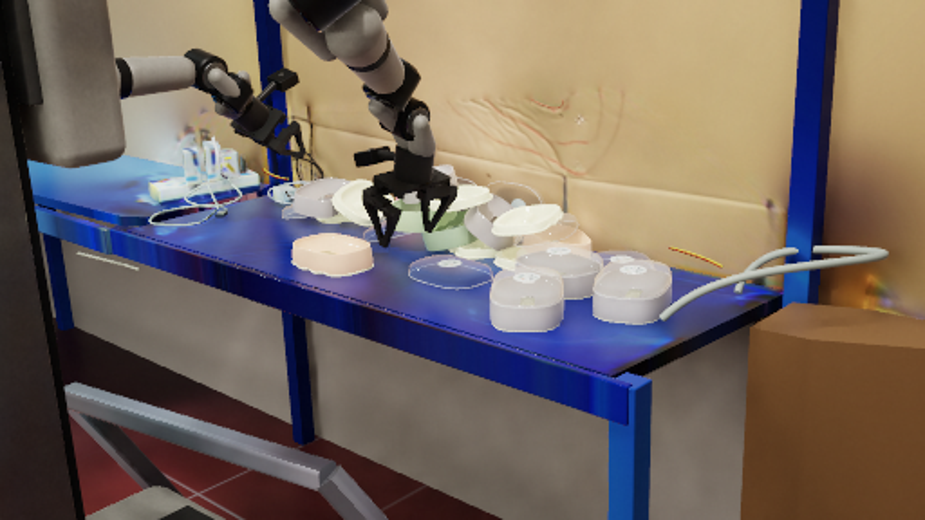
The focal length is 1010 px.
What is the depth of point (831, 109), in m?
1.314
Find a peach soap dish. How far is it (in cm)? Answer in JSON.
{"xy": [353, 259], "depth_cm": 156.0}
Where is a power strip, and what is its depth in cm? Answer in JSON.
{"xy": [170, 195], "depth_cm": 205.2}
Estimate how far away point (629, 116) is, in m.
1.530
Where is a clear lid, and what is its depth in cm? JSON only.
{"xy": [454, 269], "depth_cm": 150.1}
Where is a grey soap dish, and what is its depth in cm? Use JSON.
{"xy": [302, 201], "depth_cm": 184.8}
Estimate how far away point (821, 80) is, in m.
1.280
